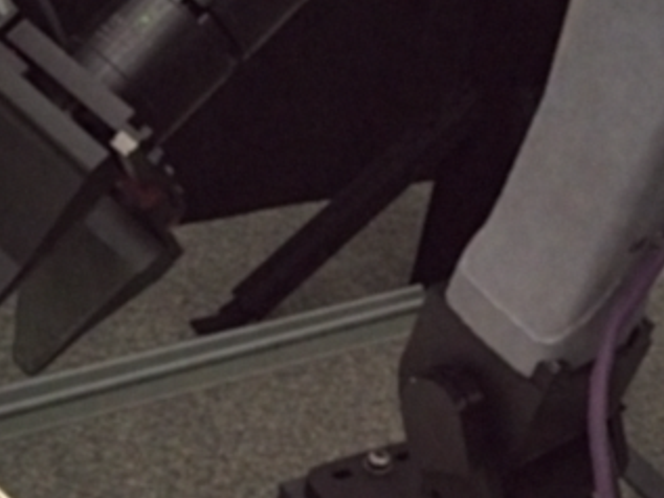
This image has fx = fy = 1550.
Hey, which is nearer the camera, point [426, 390] or point [185, 453]?

point [426, 390]

How much deeper does point [520, 137] sit in the image than point [443, 379]?

around 52.3 inches

Which is further off, point [164, 72] or point [591, 319]?

point [164, 72]

Point [520, 137] from point [426, 390], distance?

around 53.3 inches

How far is point [443, 379] to point [164, 72]?

around 6.8 inches

What's the distance to point [422, 381] from the camera position?

around 22.7 inches

